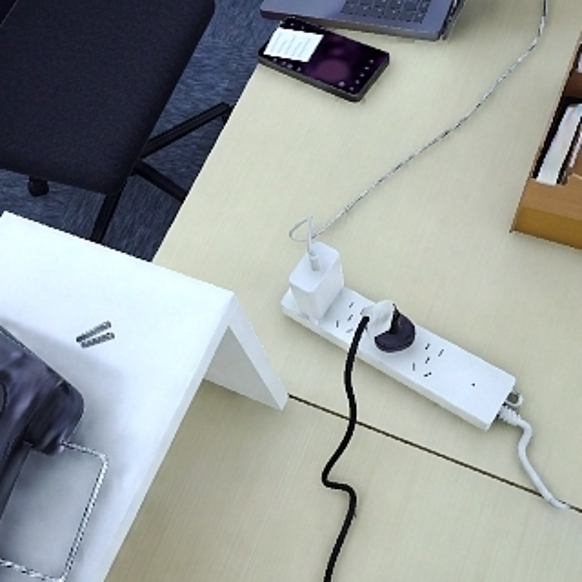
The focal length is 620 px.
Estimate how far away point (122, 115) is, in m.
1.20
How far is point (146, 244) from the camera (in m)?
1.62
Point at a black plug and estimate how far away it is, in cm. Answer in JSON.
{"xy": [399, 335], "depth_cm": 56.9}
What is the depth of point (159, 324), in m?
0.40
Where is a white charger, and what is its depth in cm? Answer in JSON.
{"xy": [326, 280], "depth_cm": 57.1}
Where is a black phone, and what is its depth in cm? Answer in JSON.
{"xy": [290, 57], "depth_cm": 78.7}
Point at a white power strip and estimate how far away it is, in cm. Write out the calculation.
Pixel: (457, 371)
Endpoints: (429, 399), (457, 345)
Size in pixels = sqrt((457 - 429)^2 + (399 - 345)^2) = 61 px
Physical size ≈ 5.6 cm
Distance = focal length * physical size / size in pixels = 620 * 5.6 / 61 = 56.9 cm
